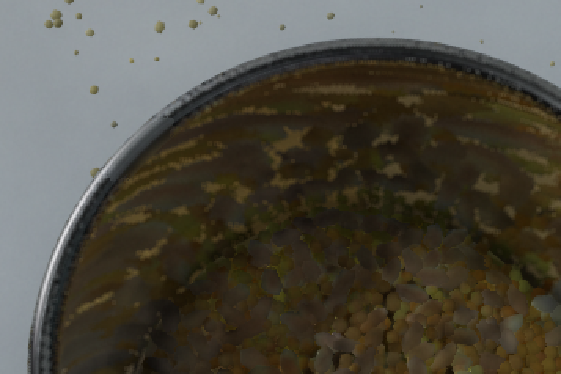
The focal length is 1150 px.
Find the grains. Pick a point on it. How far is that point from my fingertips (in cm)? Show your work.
Where the fingertips would meet: pixel (372, 206), depth ≈ 10.8 cm
Grains: pixel (434, 274), depth ≈ 15.3 cm
Ahead = object depth − fingertip depth = 15.3 − 10.8 = 4.5 cm
Right of the fingertips ≈ 0.9 cm
Down from the fingertips ≈ 1.1 cm
Distance = √(ahead² + right² + down²) = √(4.5² + 0.9² + 1.1²) = 4.7 cm
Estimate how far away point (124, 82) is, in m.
0.210
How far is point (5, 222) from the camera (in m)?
0.198
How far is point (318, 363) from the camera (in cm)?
14.4
